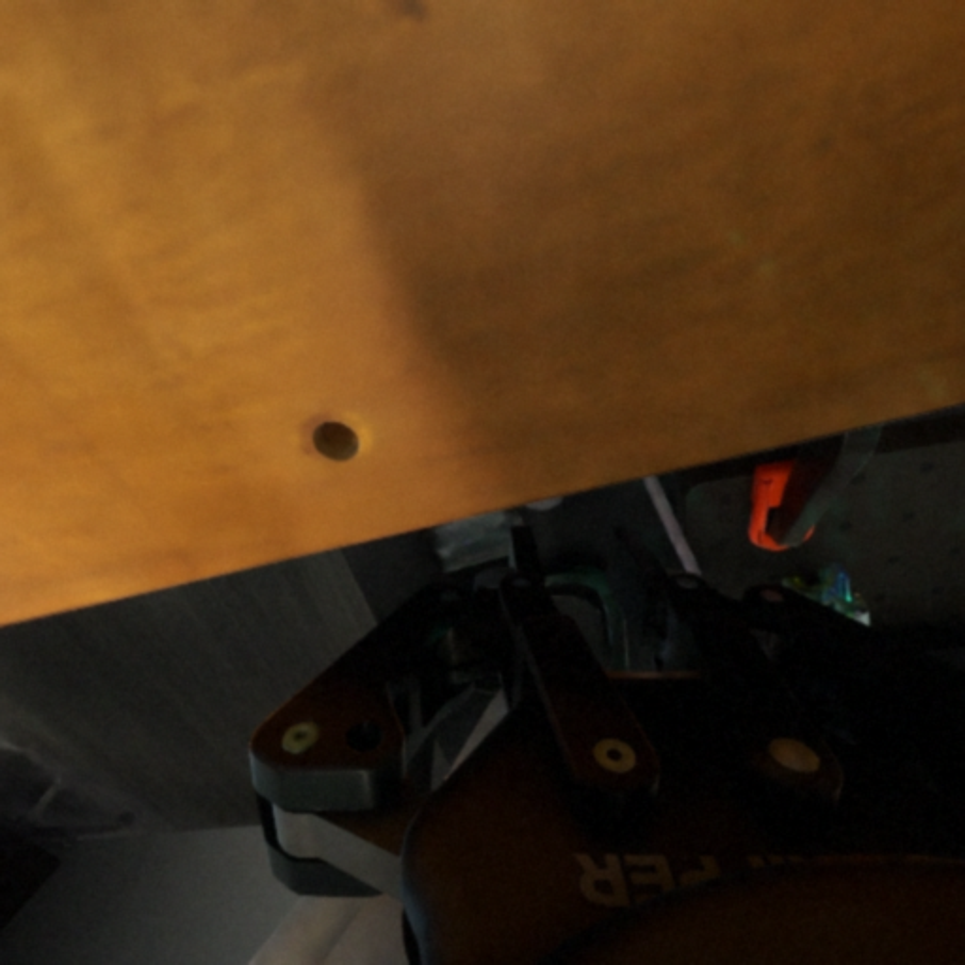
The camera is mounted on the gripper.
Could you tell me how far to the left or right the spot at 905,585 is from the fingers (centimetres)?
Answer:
right: 16.9
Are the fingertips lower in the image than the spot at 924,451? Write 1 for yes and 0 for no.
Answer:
1
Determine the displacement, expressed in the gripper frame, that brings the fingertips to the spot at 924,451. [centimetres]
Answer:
right: 14.0, up: 2.9, forward: 2.8
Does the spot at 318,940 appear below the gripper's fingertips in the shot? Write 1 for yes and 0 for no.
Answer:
1
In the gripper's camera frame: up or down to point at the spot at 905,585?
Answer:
down
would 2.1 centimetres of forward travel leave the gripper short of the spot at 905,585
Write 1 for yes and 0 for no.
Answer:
1
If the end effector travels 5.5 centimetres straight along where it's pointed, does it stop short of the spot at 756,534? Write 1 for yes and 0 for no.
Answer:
0
